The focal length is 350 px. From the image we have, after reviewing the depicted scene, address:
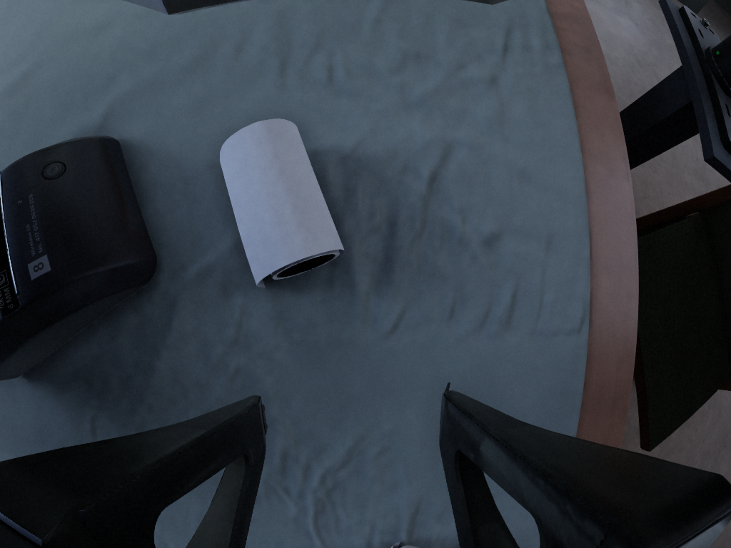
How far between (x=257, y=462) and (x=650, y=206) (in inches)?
41.91

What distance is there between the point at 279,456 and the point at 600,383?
6.45 inches

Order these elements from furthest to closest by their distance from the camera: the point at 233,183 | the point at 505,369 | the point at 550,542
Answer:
1. the point at 505,369
2. the point at 233,183
3. the point at 550,542

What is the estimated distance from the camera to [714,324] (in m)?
0.403

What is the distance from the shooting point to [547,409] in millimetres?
148

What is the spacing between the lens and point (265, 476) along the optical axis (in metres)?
0.136

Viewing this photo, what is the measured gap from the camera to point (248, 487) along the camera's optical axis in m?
0.071

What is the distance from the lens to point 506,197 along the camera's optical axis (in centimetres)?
15.7

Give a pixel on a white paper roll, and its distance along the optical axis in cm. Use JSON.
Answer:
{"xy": [274, 237], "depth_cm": 11.7}

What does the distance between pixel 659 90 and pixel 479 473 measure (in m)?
0.434

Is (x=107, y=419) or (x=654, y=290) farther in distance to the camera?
(x=654, y=290)

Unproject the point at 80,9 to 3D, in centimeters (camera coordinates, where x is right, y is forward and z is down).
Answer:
(-22.8, 15.9, -21.1)

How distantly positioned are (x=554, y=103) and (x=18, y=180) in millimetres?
279

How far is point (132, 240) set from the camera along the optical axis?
0.433 feet

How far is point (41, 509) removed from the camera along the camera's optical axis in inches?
0.76

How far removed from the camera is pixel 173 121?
152mm

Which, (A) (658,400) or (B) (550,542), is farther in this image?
(A) (658,400)

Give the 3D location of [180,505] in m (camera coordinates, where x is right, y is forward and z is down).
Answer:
(-0.091, 0.132, 0.114)
